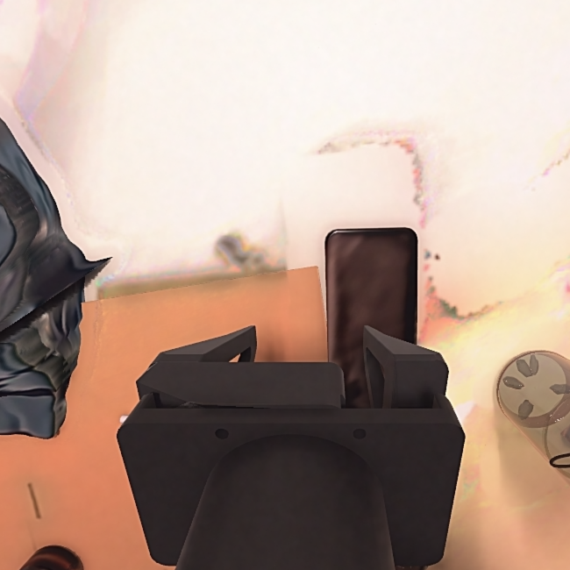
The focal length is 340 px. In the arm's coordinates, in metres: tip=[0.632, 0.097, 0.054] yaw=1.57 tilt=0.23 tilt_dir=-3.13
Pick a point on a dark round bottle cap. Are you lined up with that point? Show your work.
Dark round bottle cap: pixel (59, 563)
Where the gripper would land: (316, 300)
Gap right in the image ≈ -0.241 m
Gap up in the image ≈ -0.247 m
Image right, in the arm's axes = (cos(yaw), sin(yaw)) = (cos(1.57), sin(1.57)) = (0.001, 1.000)
Image up, in the arm's axes = (-sin(yaw), cos(yaw)) = (-1.000, 0.001)
Move = gap right * image right + gap up * image up = -0.241 * (0.001, 1.000) + (-0.247) * (-1.000, 0.001) = (0.247, -0.241) m
Goal = tip + move = (0.632, 0.097) + (0.247, -0.241) = (0.879, -0.144) m
Length of the move = sqrt(0.247^2 + (-0.241)^2) = 0.345 m
Lined up (within 0.02 m)? 0.345 >= 0.02, so no
